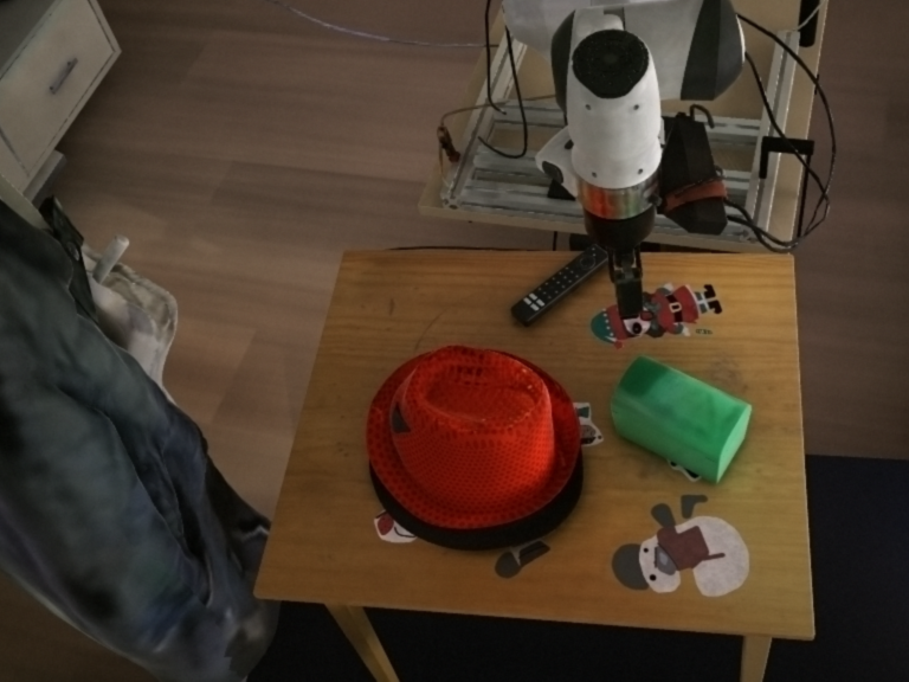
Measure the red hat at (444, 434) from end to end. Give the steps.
Real size ≈ 24.3 cm
Endpoints: (367, 422), (577, 455)
Size in the image = √((577 - 367)² + (455 - 422)²) = 213 px
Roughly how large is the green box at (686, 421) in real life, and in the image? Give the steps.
Real size ≈ 14.8 cm
Endpoints: (616, 386), (738, 447)
Size in the image = √((738 - 616)² + (447 - 386)²) = 136 px
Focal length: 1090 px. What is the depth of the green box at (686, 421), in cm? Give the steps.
Distance = focal length · real size / size in the image = 1090 · 14.8 / 136 = 118.6 cm
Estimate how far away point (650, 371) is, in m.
1.209
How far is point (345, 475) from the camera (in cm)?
128.0
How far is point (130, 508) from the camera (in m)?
1.156
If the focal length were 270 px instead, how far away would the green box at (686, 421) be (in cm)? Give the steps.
Distance = focal length · real size / size in the image = 270 · 14.8 / 136 = 29.4 cm
